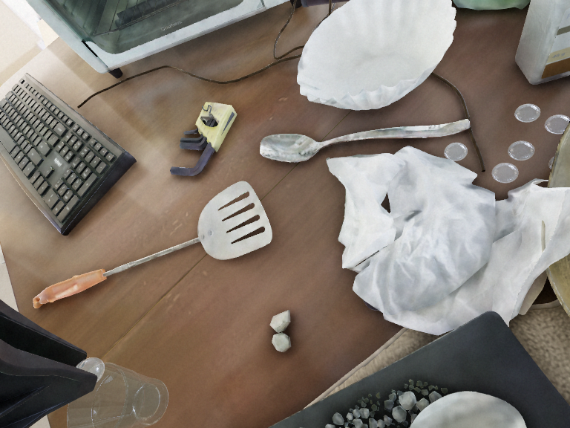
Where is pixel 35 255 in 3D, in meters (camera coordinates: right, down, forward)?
(-0.328, 0.055, 0.440)

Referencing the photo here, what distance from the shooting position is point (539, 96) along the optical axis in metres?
0.31

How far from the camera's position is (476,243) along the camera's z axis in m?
0.24

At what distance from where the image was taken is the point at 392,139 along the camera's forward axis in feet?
1.12

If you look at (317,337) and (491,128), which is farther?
(491,128)

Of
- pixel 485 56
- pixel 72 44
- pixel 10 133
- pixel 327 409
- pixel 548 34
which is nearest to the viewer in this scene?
pixel 327 409

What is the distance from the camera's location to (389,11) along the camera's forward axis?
363 millimetres

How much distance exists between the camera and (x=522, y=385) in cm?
19.3

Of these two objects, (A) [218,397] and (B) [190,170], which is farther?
(B) [190,170]

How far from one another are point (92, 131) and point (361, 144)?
15.44 inches

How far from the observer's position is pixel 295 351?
0.28 metres

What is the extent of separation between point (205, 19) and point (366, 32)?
9.97 inches

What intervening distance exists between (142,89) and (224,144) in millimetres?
230

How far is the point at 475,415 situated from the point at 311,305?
13.5cm

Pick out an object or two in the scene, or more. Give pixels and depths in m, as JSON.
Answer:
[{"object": "spatula", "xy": [208, 233], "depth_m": 0.350}, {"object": "black keyboard", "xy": [56, 177], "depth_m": 0.482}, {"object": "silver spoon", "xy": [298, 144], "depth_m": 0.374}, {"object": "white crumpled plastic bag", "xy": [418, 272], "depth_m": 0.236}, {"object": "white fluted bowl", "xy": [399, 58], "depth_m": 0.375}, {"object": "clear round disc", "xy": [506, 176], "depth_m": 0.277}]

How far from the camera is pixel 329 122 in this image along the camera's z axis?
379 millimetres

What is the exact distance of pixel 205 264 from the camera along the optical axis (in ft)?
1.13

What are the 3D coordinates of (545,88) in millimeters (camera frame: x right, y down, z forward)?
(243, -117, 311)
